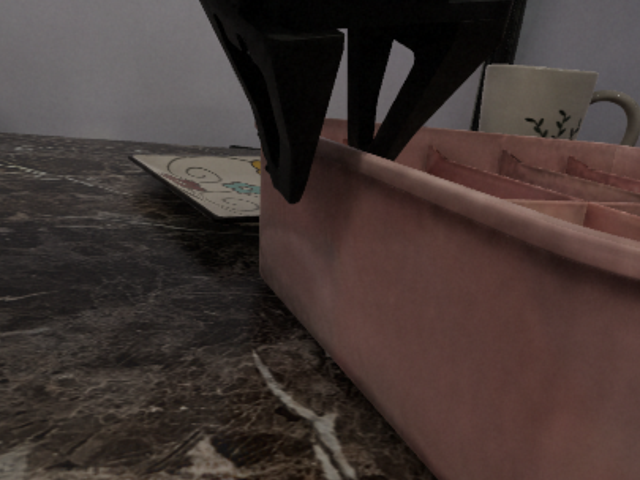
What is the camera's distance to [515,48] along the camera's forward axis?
84.4 cm

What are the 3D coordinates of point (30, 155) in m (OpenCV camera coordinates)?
(-0.282, -0.082, 0.500)

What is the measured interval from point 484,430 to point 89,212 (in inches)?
11.74

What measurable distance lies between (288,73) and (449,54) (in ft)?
0.167

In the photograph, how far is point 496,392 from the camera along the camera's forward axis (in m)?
0.134

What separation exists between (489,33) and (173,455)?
14.9 cm

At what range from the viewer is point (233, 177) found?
1.625ft

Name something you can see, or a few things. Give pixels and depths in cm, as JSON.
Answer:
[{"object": "beige mug", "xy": [564, 109], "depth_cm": 49.8}, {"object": "flowered square slab", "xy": [223, 177], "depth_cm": 48.9}]

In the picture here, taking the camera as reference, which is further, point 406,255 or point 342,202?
point 342,202

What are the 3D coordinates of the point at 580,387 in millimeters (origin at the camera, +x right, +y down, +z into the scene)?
(51, 29, 116)

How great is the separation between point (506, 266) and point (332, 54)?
0.067 metres

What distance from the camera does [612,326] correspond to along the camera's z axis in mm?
109

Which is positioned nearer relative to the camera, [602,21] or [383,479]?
[383,479]

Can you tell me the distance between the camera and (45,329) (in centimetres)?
20.5

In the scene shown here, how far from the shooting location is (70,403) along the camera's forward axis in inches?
6.57

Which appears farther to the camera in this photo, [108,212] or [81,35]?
[81,35]

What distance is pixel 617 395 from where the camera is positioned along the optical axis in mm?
113

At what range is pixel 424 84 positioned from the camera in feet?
0.549
